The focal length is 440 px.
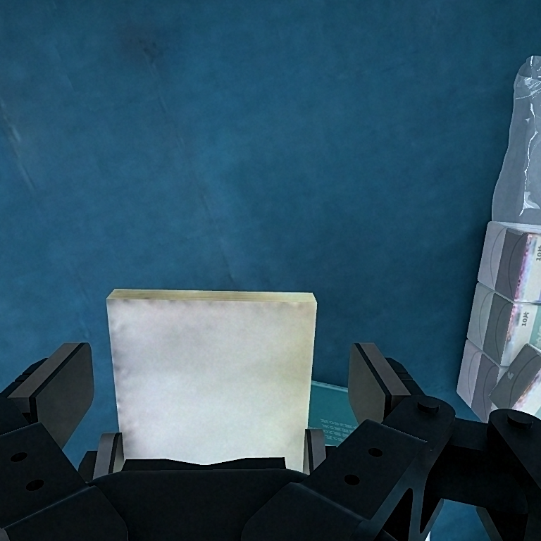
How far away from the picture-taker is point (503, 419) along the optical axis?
0.098 metres

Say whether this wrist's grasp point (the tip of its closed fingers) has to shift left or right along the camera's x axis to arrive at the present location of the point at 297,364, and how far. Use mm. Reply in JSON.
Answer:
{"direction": "right", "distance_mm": 26}

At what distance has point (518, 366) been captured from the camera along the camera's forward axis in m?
0.328

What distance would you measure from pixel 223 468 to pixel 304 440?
9.6 centimetres

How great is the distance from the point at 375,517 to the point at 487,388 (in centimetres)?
33.6

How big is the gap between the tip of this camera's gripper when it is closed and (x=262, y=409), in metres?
0.030

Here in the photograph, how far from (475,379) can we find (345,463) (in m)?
0.344

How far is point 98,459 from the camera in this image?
15.7 cm

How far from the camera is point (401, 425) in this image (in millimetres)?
95

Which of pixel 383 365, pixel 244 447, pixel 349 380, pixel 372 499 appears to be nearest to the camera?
pixel 372 499

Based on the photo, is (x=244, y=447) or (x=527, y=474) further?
(x=244, y=447)

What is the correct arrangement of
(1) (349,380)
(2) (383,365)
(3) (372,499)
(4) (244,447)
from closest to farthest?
1. (3) (372,499)
2. (2) (383,365)
3. (1) (349,380)
4. (4) (244,447)

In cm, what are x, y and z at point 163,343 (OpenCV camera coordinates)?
(-3.9, 2.6, 15.8)

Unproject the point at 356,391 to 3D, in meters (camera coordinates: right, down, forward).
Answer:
(0.027, 0.038, 0.138)

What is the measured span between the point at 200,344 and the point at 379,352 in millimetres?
64

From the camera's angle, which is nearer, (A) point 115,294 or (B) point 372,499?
(B) point 372,499

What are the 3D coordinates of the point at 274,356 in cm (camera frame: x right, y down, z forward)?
(0.1, 3.2, 16.2)

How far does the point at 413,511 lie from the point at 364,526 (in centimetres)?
2.7

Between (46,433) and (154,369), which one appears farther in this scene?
(154,369)

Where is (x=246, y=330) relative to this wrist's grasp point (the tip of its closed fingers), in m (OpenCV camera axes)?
(0.008, -0.010, 0.007)

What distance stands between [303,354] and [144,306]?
0.197ft

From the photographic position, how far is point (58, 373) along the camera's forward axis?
11.7 cm

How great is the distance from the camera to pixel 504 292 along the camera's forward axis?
335mm

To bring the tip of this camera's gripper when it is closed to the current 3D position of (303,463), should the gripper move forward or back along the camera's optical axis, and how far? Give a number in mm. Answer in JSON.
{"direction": "forward", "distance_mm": 24}

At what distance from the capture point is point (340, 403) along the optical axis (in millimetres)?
367

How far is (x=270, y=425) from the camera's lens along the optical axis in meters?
0.170

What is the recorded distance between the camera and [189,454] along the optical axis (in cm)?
17.1
